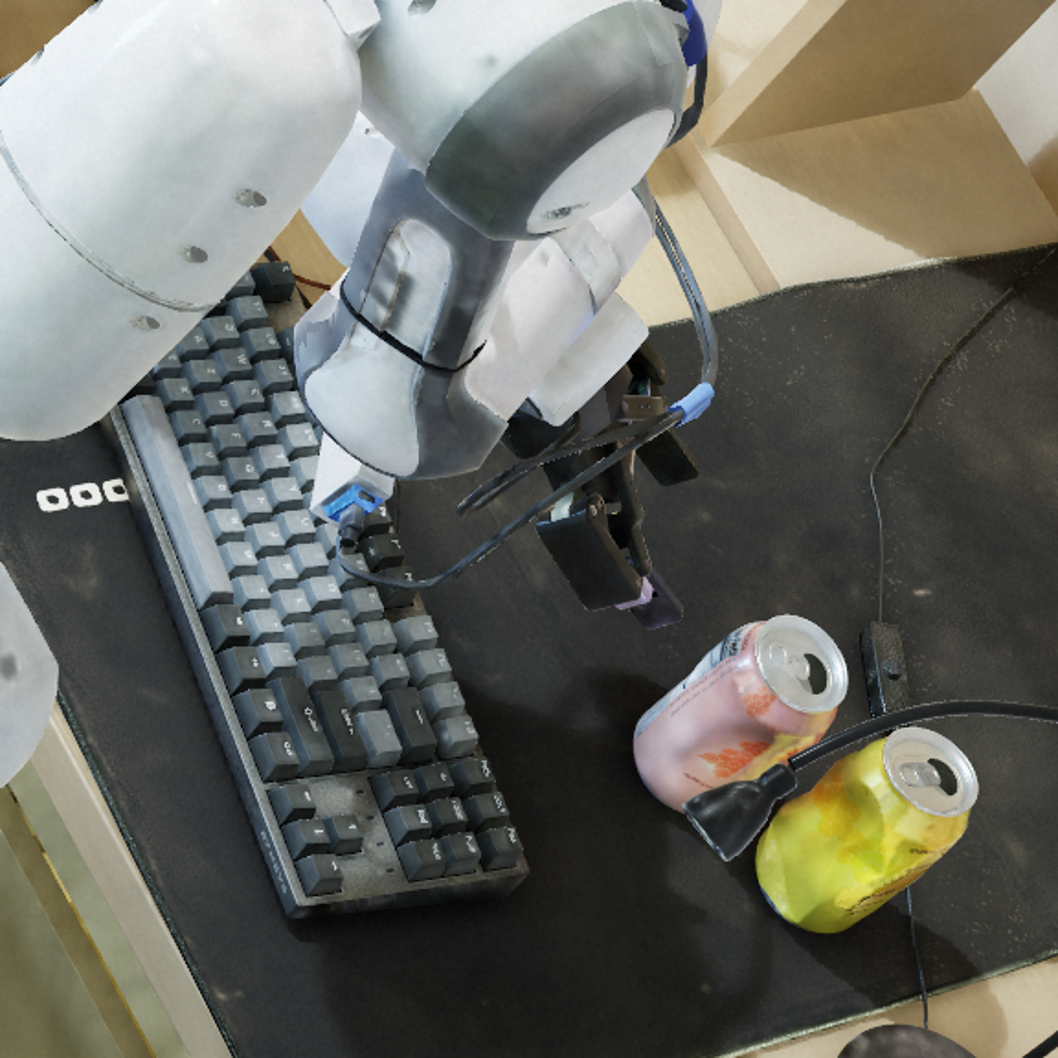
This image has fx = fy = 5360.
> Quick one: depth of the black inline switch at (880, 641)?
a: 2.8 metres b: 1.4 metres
a: 2.8 metres
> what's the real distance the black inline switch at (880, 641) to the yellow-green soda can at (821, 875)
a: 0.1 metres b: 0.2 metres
b: 0.2 metres
